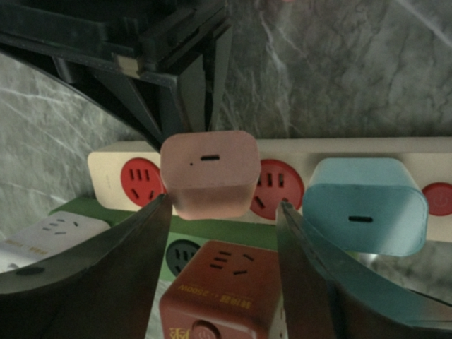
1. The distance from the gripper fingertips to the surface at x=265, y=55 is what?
I'd put it at 0.092 meters.
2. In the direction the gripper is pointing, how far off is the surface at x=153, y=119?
0.031 meters.
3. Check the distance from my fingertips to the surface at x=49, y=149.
That's about 0.214 meters.
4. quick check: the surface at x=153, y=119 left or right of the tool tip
That's left.
